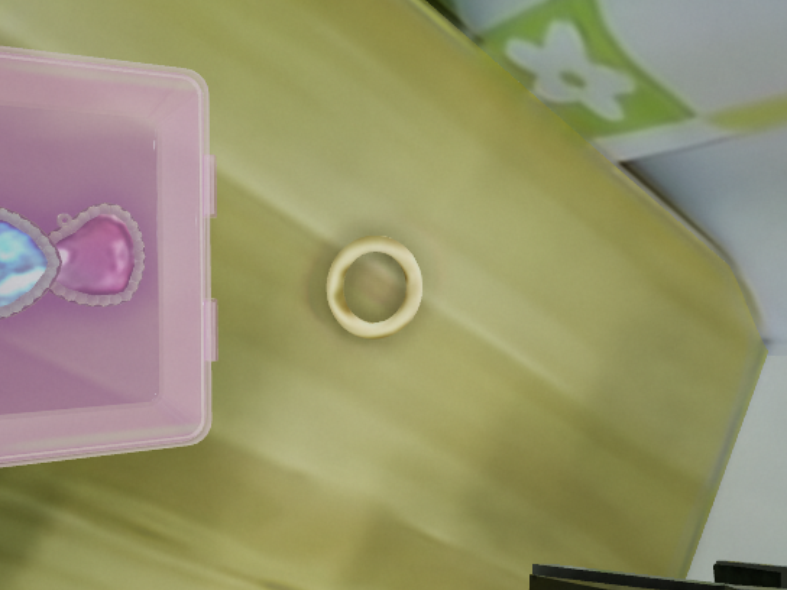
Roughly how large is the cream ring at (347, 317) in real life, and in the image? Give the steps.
Real span ≈ 3.9 cm
Edges: (374, 235), (374, 339)
Span in the image = 339 - 235 = 104 px
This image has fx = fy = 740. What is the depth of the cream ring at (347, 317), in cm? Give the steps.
Depth = focal length × real span / span in the image = 740 × 3.9 / 104 = 27.8 cm
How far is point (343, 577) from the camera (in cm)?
27.7
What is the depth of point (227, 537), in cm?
25.6
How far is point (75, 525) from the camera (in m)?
0.233
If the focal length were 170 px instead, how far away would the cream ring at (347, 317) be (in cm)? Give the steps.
Depth = focal length × real span / span in the image = 170 × 3.9 / 104 = 6.4 cm
